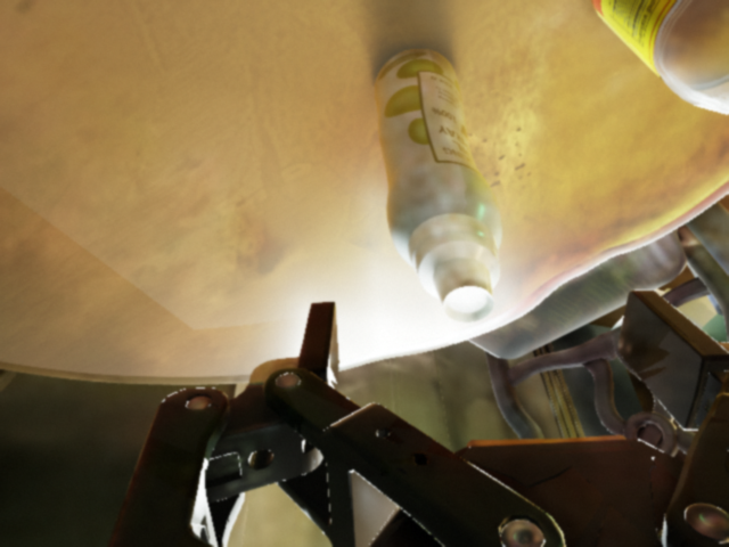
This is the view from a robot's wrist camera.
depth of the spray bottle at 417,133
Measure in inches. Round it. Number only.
10
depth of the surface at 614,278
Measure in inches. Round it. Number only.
34
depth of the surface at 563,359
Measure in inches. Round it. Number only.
39
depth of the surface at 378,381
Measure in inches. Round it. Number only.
51
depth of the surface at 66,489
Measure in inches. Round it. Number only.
38
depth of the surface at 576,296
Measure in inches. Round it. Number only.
35
